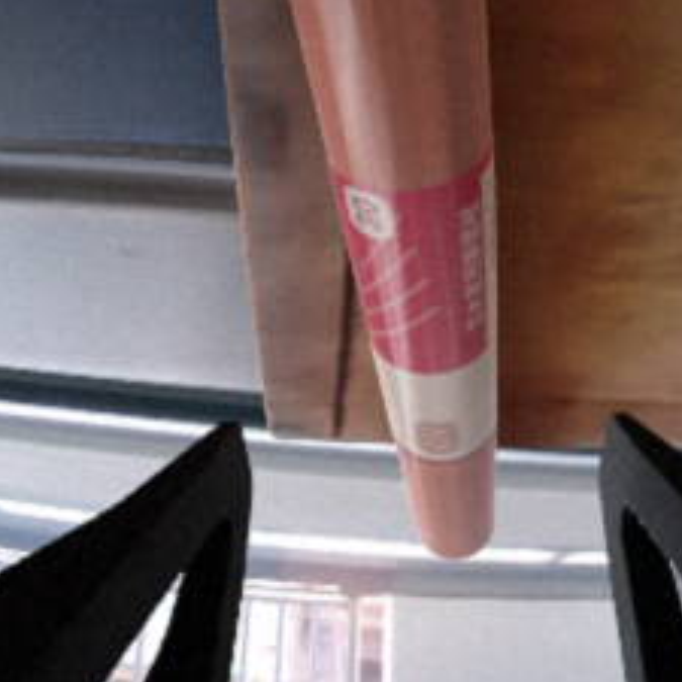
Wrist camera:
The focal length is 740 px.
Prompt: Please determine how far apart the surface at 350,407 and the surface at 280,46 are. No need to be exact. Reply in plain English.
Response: It's about 13 cm.

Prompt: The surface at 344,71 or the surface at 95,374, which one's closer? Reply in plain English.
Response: The surface at 344,71 sits closer.

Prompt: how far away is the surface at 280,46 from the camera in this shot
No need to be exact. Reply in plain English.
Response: Depth: 14 cm.

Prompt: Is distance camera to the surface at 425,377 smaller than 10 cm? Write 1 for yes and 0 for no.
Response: 0

